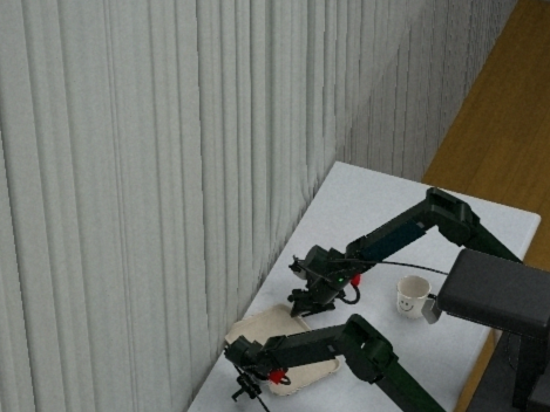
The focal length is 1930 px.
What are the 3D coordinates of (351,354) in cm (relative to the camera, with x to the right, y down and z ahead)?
(15.6, 30.4, 395.0)

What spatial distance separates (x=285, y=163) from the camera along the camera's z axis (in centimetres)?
457.4

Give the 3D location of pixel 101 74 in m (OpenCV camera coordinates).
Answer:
(-0.304, -0.231, 3.382)

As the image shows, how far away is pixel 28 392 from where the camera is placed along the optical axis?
11.305ft

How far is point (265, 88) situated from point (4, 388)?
1.20m

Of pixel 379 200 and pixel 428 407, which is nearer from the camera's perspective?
pixel 428 407

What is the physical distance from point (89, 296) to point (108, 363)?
0.768ft

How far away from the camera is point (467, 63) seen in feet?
20.43

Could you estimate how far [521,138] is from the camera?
6.18 metres

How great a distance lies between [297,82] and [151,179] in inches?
32.71

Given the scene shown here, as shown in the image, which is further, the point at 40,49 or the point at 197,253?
the point at 197,253

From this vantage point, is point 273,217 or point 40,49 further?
point 273,217

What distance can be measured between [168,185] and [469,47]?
2528mm

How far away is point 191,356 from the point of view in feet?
14.06

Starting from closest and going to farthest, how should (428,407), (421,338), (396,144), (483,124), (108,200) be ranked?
(108,200) → (428,407) → (421,338) → (396,144) → (483,124)

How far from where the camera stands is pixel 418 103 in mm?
5708

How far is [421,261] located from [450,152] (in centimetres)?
148.5

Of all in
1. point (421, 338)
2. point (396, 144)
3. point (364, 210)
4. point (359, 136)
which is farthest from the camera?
point (396, 144)

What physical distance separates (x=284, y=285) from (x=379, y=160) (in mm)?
918

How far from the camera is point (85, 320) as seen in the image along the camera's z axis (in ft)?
11.85

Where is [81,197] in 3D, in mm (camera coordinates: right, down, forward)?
(-345, -16, 3442)

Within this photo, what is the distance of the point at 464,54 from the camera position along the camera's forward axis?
6.14 m

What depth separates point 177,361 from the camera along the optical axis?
13.766 ft
